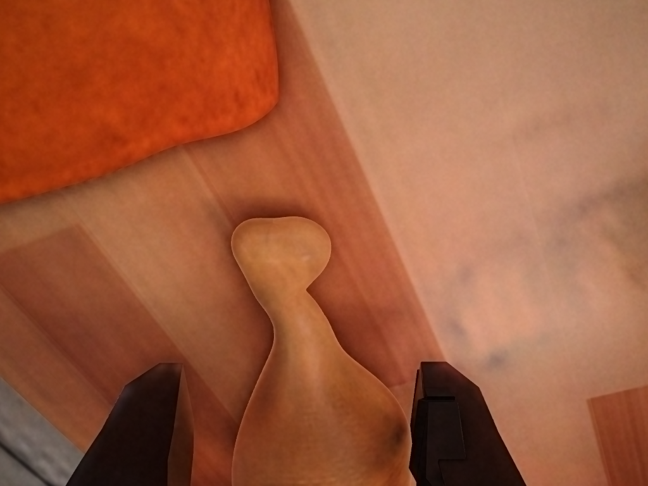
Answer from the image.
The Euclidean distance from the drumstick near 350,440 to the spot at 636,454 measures 94 mm.
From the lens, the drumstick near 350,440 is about 133 mm away.
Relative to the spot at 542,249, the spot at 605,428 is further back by 36 mm.
